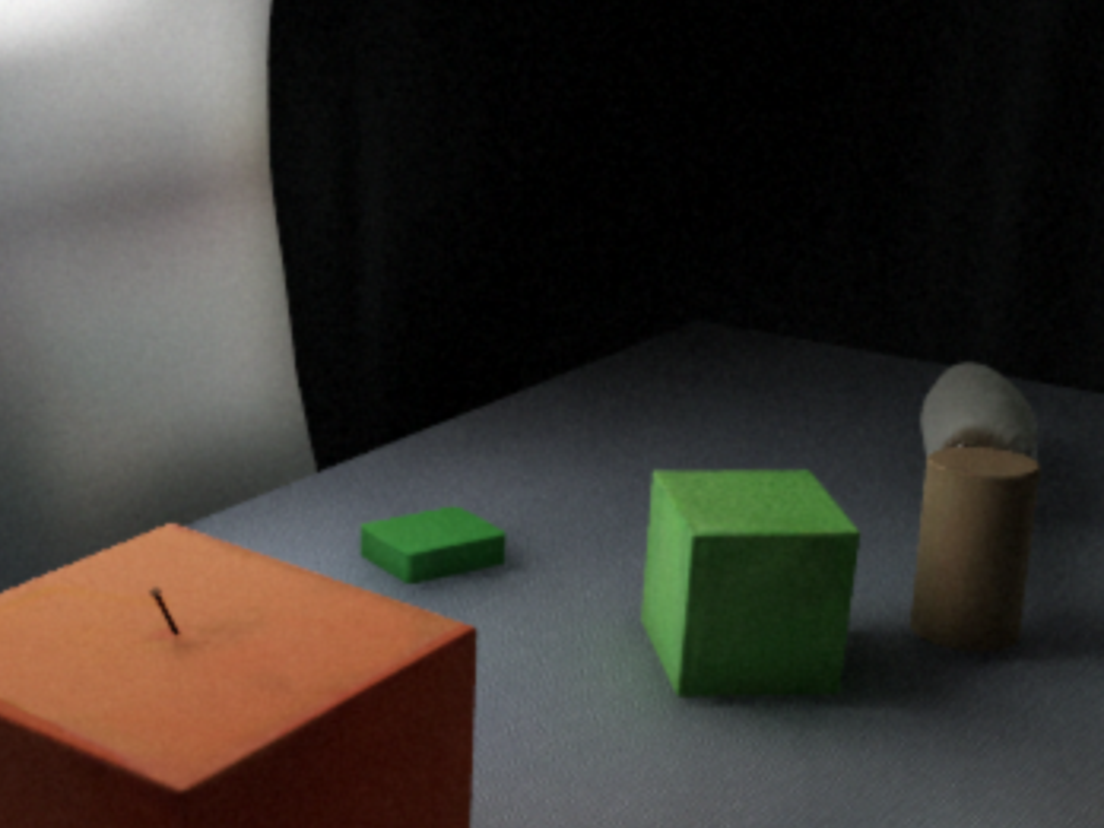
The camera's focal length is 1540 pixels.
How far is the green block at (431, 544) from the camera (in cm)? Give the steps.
True span ≈ 5.9 cm
Edge pixels: (362, 558), (503, 531)
Span in the image = sqrt((503 - 362)^2 + (558 - 531)^2) = 144 px
Distance from the camera = focal length * true span / span in the image = 1540 * 5.9 / 144 = 63.1 cm
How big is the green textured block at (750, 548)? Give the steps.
True span ≈ 8.2 cm
Edge pixels: (750, 470), (750, 693)
Span in the image = 693 - 470 = 223 px
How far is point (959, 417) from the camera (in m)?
0.672
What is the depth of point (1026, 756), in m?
0.497
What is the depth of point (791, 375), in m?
0.883
